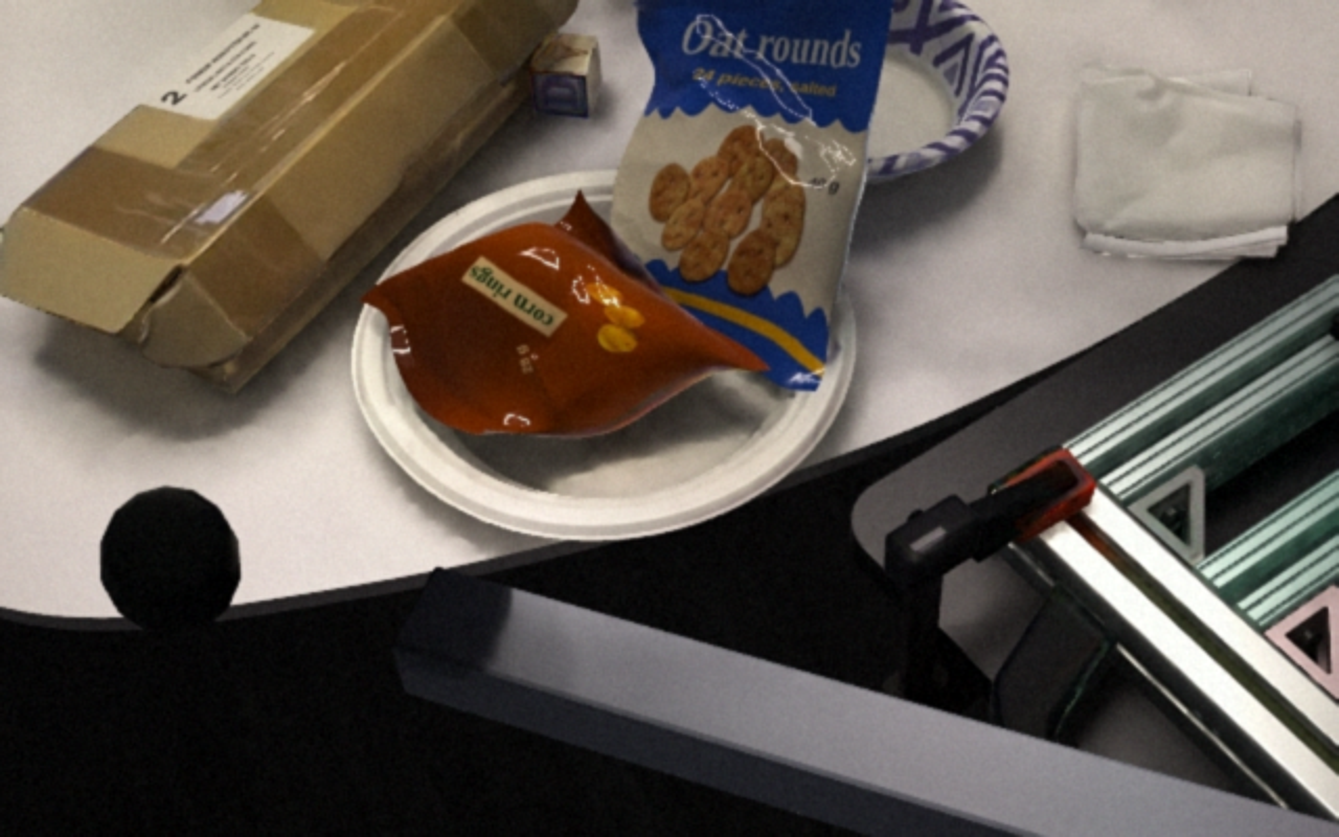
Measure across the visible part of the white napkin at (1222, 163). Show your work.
Physical size ≈ 10.9 cm
Endpoints: (1077, 156), (1301, 167)
Apparent size = sqrt((1301 - 1077)^2 + (167 - 156)^2) = 224 px
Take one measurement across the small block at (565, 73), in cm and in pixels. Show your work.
Physical size ≈ 4.1 cm
Endpoints: (561, 114), (570, 33)
Apparent size = sqrt((570 - 561)^2 + (114 - 33)^2) = 81 px
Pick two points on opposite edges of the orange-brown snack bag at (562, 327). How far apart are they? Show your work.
Physical size ≈ 9.9 cm
Endpoints: (516, 226), (609, 430)
Apparent size = sqrt((609 - 516)^2 + (430 - 226)^2) = 224 px
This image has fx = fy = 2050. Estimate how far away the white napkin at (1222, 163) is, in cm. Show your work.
Depth = focal length * physical size / apparent size = 2050 * 10.9 / 224 = 99.8 cm
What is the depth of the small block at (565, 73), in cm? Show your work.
Depth = focal length * physical size / apparent size = 2050 * 4.1 / 81 = 103.8 cm
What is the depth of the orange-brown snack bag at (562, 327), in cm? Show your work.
Depth = focal length * physical size / apparent size = 2050 * 9.9 / 224 = 90.6 cm
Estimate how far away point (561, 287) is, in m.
0.874
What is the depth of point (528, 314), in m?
0.876
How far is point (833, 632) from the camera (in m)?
1.764
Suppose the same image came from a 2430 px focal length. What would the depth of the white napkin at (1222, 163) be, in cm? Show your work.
Depth = focal length * physical size / apparent size = 2430 * 10.9 / 224 = 118.2 cm
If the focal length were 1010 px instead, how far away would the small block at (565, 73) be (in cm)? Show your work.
Depth = focal length * physical size / apparent size = 1010 * 4.1 / 81 = 51.1 cm
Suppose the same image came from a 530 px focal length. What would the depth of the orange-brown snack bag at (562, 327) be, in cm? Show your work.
Depth = focal length * physical size / apparent size = 530 * 9.9 / 224 = 23.4 cm
